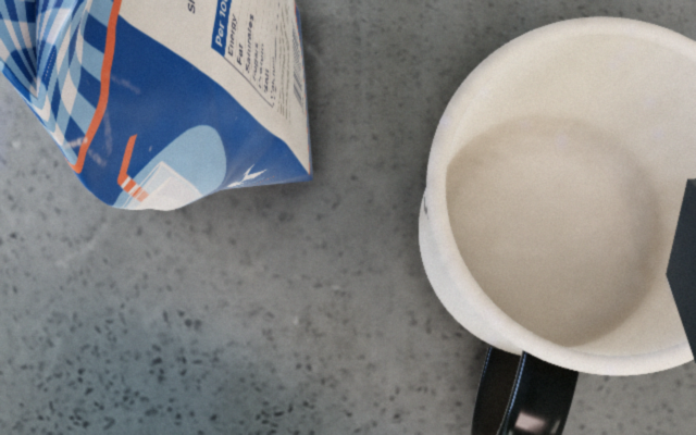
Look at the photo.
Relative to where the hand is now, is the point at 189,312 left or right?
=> Left
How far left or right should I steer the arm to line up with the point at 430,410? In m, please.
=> Right by 0.039 m
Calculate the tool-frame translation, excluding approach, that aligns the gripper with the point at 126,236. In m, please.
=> Left by 0.072 m, then down by 0.113 m
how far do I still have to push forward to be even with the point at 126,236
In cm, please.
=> Approx. 19.2 cm
